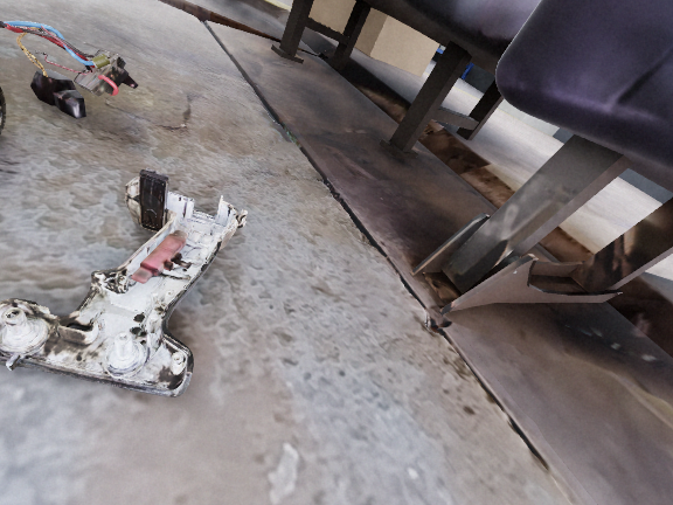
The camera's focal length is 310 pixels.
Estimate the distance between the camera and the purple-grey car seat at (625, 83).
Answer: 19.8 centimetres.
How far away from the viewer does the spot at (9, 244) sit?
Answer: 17.8 centimetres.
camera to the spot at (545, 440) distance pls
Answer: 26.7 centimetres.
